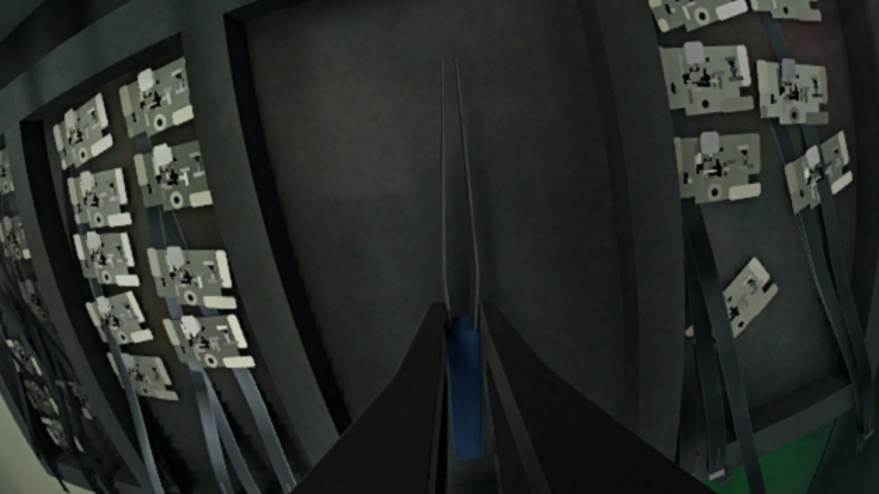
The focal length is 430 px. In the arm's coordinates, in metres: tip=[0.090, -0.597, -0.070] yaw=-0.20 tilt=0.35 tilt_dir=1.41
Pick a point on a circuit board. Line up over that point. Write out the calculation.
Circuit board: pixel (708, 72)
Going straight down, the gripper lands at: (459, 284)
Error right in the picture ≈ 0.080 m
Error up in the picture ≈ 0.064 m
Picture right, in the arm's axes = (cos(yaw), sin(yaw)) = (cos(-0.20), sin(-0.20)) = (0.980, -0.199)
Picture up, in the arm's axes = (-sin(yaw), cos(yaw)) = (0.199, 0.980)
Move = error right × picture right + error up × picture up = 0.080 × (0.980, -0.199) + 0.064 × (0.199, 0.980) = (0.091, 0.047) m
New position = tip + move = (0.090, -0.597) + (0.091, 0.047) = (0.181, -0.550) m
Distance to move = √(0.091² + 0.047²) = 0.102 m
Lined up already (within 0.02 m)? 0.102 ≥ 0.02, so no
